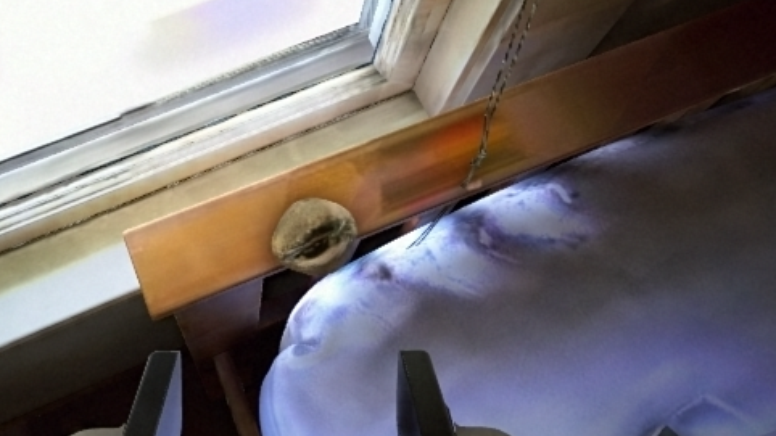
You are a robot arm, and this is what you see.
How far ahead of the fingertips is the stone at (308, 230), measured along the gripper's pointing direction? 350 millimetres more.
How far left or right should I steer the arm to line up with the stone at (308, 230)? Best guess: 12 millimetres right.
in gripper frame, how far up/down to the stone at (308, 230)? You'd move 97 millimetres down.
